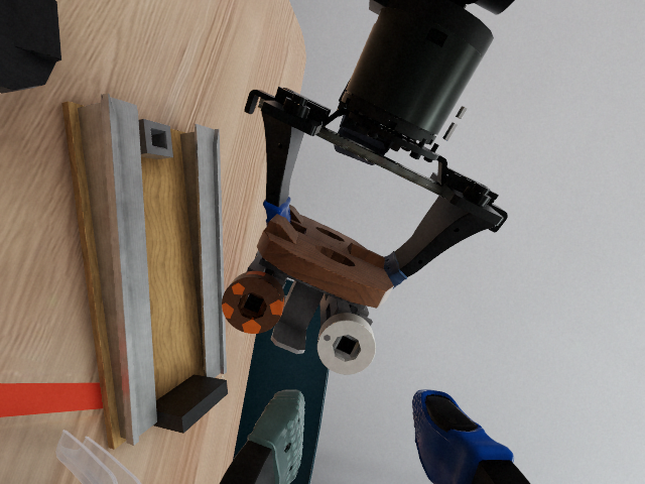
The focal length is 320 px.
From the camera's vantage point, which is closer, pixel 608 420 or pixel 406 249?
pixel 406 249

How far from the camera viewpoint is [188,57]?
34.9cm

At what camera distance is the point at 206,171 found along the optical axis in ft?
1.037

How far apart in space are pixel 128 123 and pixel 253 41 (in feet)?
1.029

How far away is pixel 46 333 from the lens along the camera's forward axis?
0.725 feet

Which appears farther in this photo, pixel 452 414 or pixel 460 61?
pixel 460 61

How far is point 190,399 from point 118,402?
0.058 meters

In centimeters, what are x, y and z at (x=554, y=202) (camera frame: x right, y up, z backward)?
(70.1, 12.0, -96.7)

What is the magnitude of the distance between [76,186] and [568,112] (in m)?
1.135

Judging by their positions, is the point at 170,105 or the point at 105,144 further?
the point at 170,105

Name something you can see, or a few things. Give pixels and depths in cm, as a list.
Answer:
- clear beaker (85, 460): 20.0 cm
- test rail (165, 342): 30.4 cm
- white wheel (352, 343): 18.4 cm
- brown wheel (243, 299): 17.4 cm

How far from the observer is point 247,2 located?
456 millimetres

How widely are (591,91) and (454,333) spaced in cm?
85.1

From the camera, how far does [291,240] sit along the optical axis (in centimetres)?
16.6

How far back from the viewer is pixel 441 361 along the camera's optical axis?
124.8cm

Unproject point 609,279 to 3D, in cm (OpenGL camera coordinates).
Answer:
(87.6, -11.6, -97.9)

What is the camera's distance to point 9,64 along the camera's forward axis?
0.152 m

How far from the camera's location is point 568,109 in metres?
0.891
